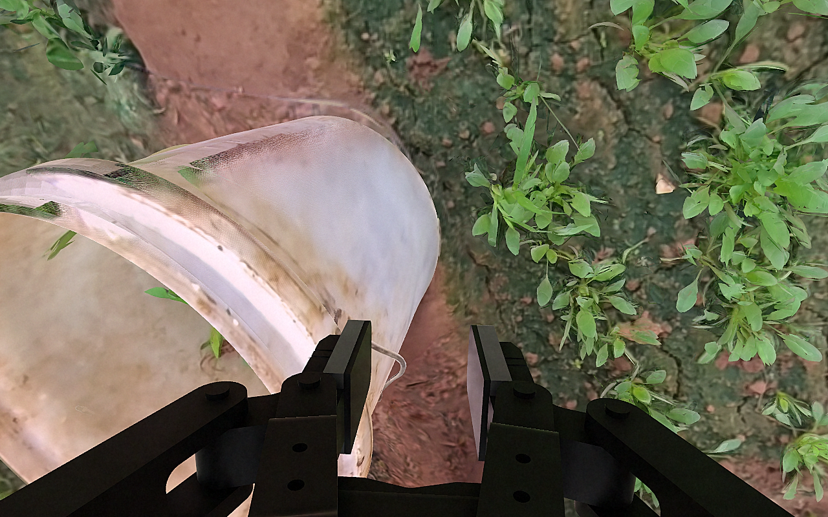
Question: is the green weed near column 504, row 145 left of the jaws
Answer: no

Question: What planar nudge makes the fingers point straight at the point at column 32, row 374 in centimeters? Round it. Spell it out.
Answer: twenty-seven centimetres to the left and ten centimetres down

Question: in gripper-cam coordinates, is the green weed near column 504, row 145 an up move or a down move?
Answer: up

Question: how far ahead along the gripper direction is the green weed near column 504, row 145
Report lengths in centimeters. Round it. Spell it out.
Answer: thirty-eight centimetres

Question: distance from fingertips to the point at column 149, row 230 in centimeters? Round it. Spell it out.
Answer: fourteen centimetres

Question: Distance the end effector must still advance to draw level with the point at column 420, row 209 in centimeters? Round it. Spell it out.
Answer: twenty-eight centimetres

